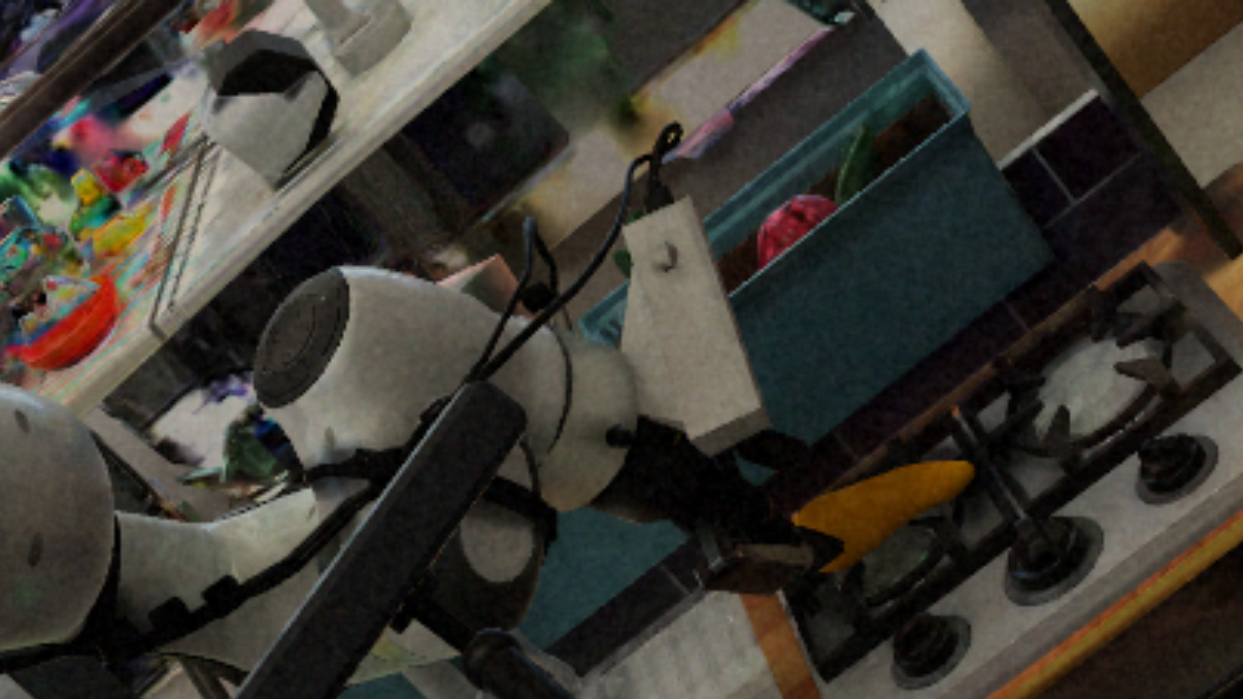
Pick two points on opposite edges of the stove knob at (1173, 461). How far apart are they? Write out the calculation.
Real span ≈ 3.7 cm
Edges: (1138, 471), (1205, 454)
Span in the image = √((1205 - 1138)² + (471 - 454)²) = 69 px
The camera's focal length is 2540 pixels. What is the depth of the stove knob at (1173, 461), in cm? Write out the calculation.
Distance from the camera = focal length × real span / span in the image = 2540 × 3.7 / 69 = 136.2 cm
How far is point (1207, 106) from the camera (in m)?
2.739
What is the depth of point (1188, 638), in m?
1.323
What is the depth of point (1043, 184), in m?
1.486
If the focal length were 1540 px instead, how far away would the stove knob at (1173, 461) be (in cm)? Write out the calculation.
Distance from the camera = focal length × real span / span in the image = 1540 × 3.7 / 69 = 82.6 cm
